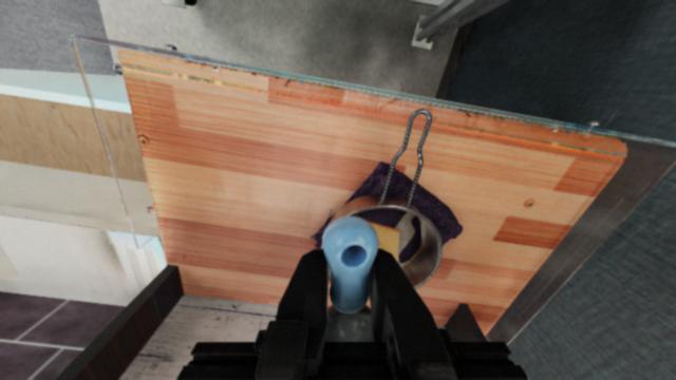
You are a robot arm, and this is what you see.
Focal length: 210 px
Q: Can you see whether the silver metal pan @ (x=419, y=264) or pixel (x=293, y=90) is farther from the camera?
[A] the silver metal pan @ (x=419, y=264)
[B] pixel (x=293, y=90)
A: [A]
Q: Can you see whether pixel (x=91, y=258) or pixel (x=274, y=188) is farther from the camera?
[A] pixel (x=274, y=188)
[B] pixel (x=91, y=258)
A: [B]
Q: Can you see whether pixel (x=336, y=261) or pixel (x=327, y=194) is farther from the camera?
[A] pixel (x=336, y=261)
[B] pixel (x=327, y=194)
A: [B]
Q: What's the distance to pixel (x=204, y=318) from the camera position?
[A] 9.1 inches
[B] 23.8 inches
[C] 14.7 inches
[D] 38.4 inches
A: [A]
Q: Tell me how far into the scene pixel (x=502, y=289) sits, measured from the camera.
[A] 23.7 inches
[B] 9.5 inches
[C] 15.0 inches
[D] 6.0 inches
A: [B]
